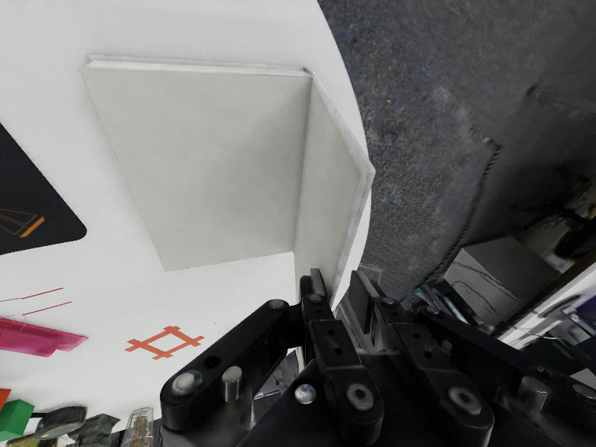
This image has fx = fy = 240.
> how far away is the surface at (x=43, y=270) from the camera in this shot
Measured from the camera, the surface at (x=43, y=270) is 304 mm away.
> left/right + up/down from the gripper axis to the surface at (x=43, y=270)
The alignment correction needed for the surface at (x=43, y=270) in the gripper's own frame is 343 mm to the left and 51 mm down.
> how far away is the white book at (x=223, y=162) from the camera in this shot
Measured from the camera, the white book at (x=223, y=162) is 244 mm away.
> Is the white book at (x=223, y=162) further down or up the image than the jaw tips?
In the image, the white book at (x=223, y=162) appears further up.
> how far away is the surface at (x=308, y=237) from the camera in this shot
Measured from the camera, the surface at (x=308, y=237) is 209 mm away.
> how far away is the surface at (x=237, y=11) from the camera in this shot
Measured from the camera, the surface at (x=237, y=11) is 202 mm away.
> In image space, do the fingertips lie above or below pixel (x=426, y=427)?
In the photo, the fingertips are above pixel (x=426, y=427).
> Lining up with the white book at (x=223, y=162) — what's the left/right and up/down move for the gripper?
For the TCP to aim directly at the white book at (x=223, y=162), the required in-plane correction is 98 mm to the left and 81 mm up.
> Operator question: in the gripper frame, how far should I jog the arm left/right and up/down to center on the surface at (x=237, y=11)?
The in-plane displacement from the gripper axis to the surface at (x=237, y=11) amounts to 73 mm to the left and 204 mm up.
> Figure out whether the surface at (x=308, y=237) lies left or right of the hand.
Compared with the jaws, the surface at (x=308, y=237) is off to the left.
